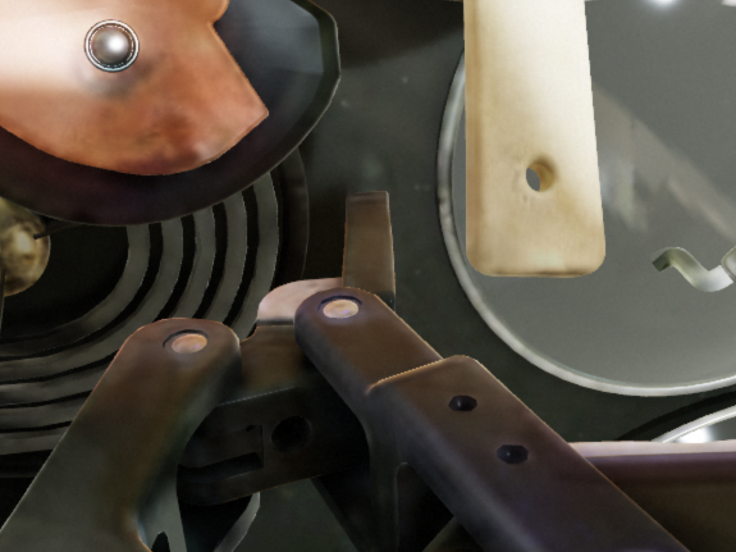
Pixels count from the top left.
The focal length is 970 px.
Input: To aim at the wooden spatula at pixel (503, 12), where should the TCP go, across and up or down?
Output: 8 mm to the left, 29 mm up.
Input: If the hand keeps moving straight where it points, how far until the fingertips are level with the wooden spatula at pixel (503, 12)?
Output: 35 mm.
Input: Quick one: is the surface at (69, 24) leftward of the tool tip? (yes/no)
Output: Yes.
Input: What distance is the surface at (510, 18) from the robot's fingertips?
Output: 45 mm.
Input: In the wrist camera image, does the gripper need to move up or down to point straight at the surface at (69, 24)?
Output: Up.
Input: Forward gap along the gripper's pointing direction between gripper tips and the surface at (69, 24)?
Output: 17 mm.
